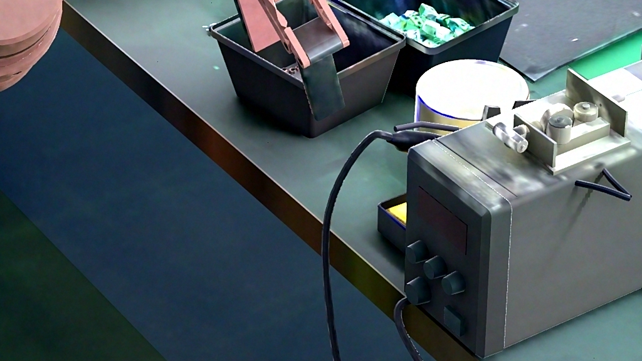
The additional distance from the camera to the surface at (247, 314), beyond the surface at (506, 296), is 120 cm.
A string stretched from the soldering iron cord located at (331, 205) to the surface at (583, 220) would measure 18 cm.
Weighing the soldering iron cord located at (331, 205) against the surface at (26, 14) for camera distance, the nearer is the surface at (26, 14).
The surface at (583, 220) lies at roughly 146 cm from the camera.
